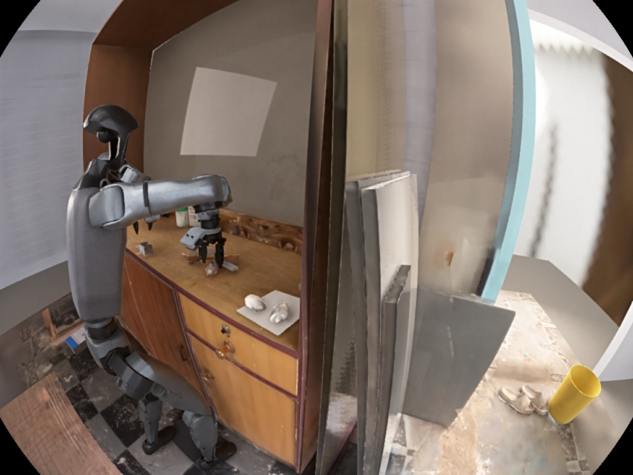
> Now find how far the dark grey sheet @ (x=395, y=324) is from the spot at pixel (x=509, y=59). Report lengths in centimetres.
84.4 cm.
> The dark grey sheet @ (x=395, y=324): less than 53 cm from camera? Reply YES or NO.
YES.
> Which of the spot at pixel (x=443, y=175) and the spot at pixel (x=174, y=115) is at the greater distance from the camera?
The spot at pixel (x=174, y=115).
> Give me the depth of the wooden cabinet @ (x=263, y=420). Report lengths in centimetres.
63.3 cm.
> Depth ordering question: the spot at pixel (x=254, y=112) in front of the spot at pixel (x=509, y=59) relative to the camera? Reply YES or NO.
NO.
> Give me the direct distance from the wooden cabinet @ (x=263, y=420) to the spot at pixel (x=458, y=279). Report lengths in centimetres.
79.4 cm.
> Estimate the camera's range to the spot at pixel (x=476, y=338). Report lengths in centimetres.
68.8 cm.
> Range to the spot at pixel (x=246, y=54), in centimetres?
79.6 cm.
